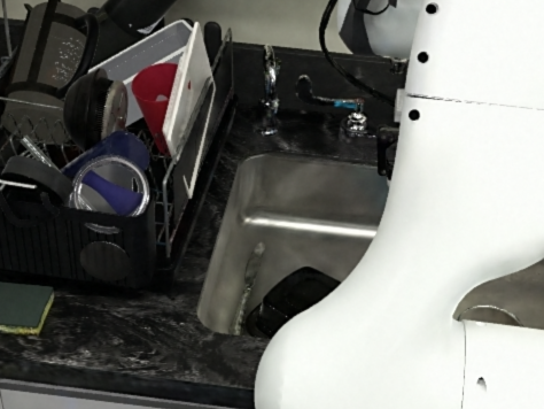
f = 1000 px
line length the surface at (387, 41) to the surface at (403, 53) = 0.025 m
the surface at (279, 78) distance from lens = 1.589 m
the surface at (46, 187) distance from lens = 1.142 m
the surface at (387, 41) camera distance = 1.054 m
